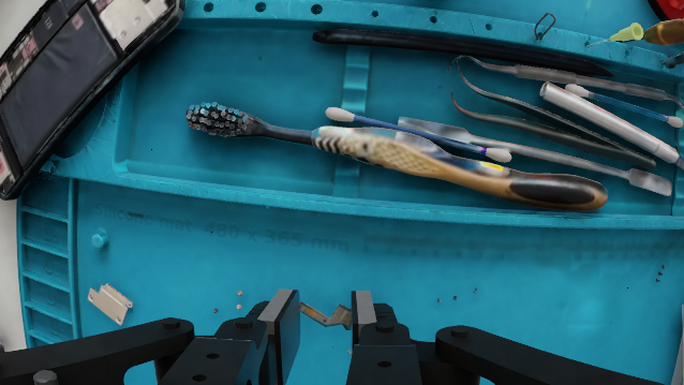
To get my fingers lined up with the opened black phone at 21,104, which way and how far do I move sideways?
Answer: Left 161 millimeters.
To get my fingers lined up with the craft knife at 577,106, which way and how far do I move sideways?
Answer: Right 110 millimeters.
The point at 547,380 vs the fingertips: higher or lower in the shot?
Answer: Lower.
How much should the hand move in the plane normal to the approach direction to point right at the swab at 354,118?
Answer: Right 11 millimeters, up 75 millimeters.
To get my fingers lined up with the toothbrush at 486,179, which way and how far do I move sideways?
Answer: Right 63 millimeters.
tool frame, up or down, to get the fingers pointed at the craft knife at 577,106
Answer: Up.
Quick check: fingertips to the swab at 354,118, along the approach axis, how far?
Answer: 28 millimeters.
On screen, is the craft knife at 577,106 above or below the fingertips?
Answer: Above.
